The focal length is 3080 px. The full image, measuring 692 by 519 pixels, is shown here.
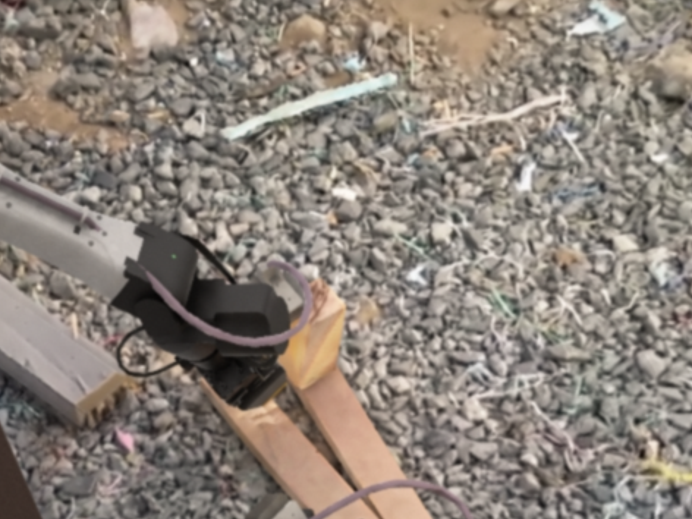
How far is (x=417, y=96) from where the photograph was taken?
3485mm

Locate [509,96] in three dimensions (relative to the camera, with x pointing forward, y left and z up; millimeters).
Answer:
(3497, -185, 185)

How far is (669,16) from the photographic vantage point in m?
3.598

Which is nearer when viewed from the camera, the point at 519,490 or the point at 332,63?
the point at 519,490

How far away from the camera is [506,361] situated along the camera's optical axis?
3.253 metres

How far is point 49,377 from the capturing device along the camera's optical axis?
124.58 inches

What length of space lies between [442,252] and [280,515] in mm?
549

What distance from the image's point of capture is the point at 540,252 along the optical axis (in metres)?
3.352

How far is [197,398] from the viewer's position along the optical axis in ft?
10.509

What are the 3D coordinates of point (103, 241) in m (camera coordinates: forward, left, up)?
(2.889, 0.228, 0.017)

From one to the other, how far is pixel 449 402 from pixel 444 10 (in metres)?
0.565

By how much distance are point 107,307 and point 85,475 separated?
0.712ft

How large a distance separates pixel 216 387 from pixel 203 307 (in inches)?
5.61

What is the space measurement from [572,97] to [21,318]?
710 millimetres

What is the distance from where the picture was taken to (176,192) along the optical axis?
3376 millimetres

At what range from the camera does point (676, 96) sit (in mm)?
3519

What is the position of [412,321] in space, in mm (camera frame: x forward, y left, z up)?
(3283, -71, -66)

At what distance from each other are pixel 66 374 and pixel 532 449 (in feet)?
1.598

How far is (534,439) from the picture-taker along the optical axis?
3190mm

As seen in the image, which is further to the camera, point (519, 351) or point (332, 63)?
point (332, 63)
